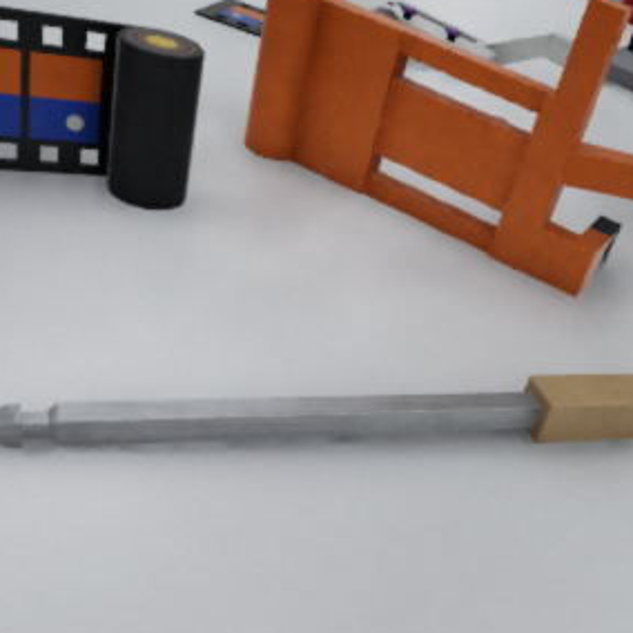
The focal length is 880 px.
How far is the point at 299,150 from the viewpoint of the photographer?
350mm

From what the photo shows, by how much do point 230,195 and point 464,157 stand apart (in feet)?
0.271

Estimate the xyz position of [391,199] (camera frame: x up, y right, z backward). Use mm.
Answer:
(43, 29, -338)

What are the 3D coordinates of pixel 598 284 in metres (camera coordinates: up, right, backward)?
(0.012, 0.106, -0.326)

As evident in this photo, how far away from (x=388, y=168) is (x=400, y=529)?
21.3cm

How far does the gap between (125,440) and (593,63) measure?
0.613ft

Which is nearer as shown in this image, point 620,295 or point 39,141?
point 39,141

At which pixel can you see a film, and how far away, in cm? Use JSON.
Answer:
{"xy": [134, 148], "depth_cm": 28.4}

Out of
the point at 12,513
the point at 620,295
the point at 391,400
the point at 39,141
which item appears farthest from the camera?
the point at 620,295

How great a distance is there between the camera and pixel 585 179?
30.1 centimetres

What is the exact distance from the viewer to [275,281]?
27.4 cm

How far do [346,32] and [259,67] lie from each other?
1.42 inches

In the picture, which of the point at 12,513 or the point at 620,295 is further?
the point at 620,295

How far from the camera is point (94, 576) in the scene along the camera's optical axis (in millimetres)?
165

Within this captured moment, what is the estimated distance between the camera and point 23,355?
218mm

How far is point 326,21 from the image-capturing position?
1.070 feet

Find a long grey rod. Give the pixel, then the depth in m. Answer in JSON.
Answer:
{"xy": [540, 408], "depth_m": 0.226}

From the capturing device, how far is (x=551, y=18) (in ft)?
2.441

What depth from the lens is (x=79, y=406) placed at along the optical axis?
0.194 meters
